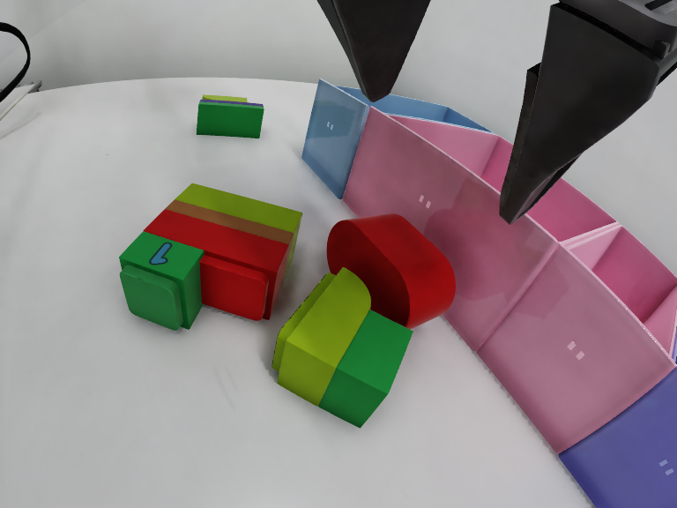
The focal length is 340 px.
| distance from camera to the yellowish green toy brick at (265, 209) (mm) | 165 |
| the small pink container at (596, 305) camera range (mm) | 108 |
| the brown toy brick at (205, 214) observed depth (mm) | 150 |
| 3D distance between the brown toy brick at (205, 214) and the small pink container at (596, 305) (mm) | 178 |
